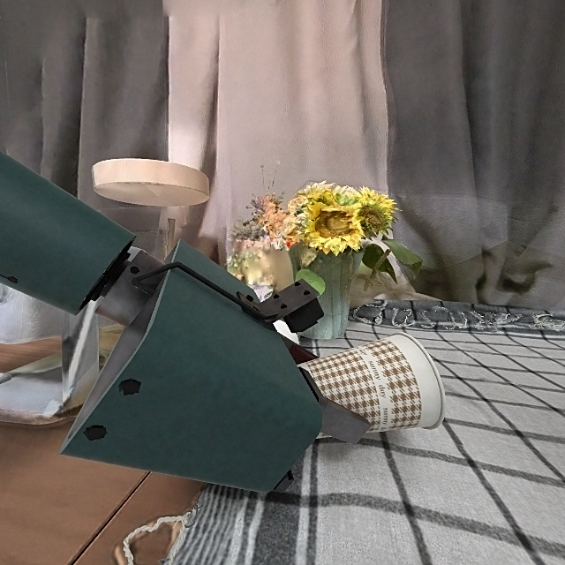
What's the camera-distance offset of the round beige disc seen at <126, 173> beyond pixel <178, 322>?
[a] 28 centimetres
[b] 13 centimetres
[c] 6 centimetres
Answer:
a
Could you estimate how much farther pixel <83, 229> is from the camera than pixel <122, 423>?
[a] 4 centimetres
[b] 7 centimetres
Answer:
a
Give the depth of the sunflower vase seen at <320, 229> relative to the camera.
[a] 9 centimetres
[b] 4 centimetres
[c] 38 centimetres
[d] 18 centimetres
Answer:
c
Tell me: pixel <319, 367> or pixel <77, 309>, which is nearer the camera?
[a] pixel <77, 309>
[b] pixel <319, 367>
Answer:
a
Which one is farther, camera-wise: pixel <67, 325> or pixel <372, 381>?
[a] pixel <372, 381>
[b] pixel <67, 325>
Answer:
b
